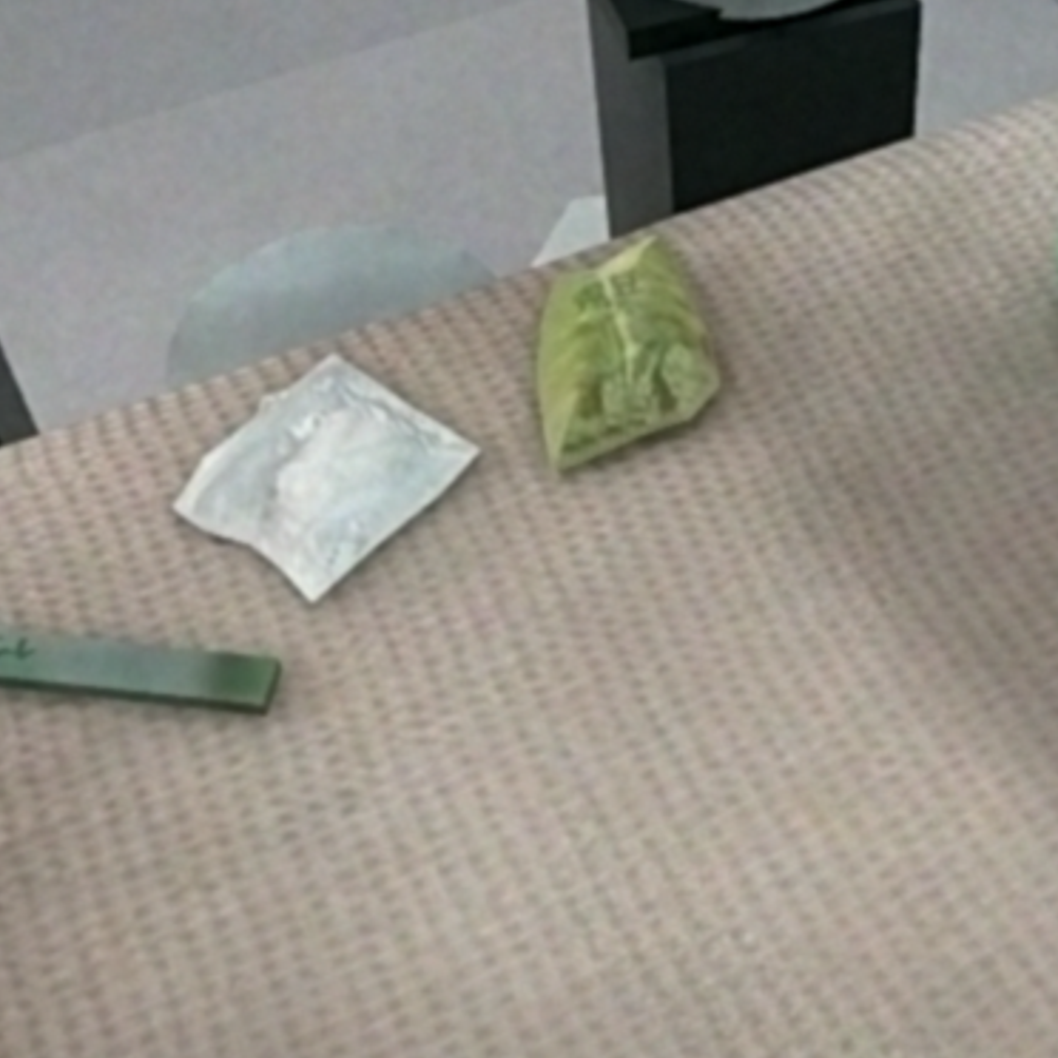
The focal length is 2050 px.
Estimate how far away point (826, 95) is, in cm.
107.1
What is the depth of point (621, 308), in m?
0.868
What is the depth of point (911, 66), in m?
1.079
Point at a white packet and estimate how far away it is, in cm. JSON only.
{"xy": [294, 473], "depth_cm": 83.3}
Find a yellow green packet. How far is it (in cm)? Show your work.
Position in the image: (629, 382)
Edges: (537, 381), (699, 316)
Apparent size = sqrt((699 - 537)**2 + (381 - 316)**2) = 175 px
Actual size ~ 7.7 cm
Depth = focal length * actual size / apparent size = 2050 * 7.7 / 175 = 90.2 cm
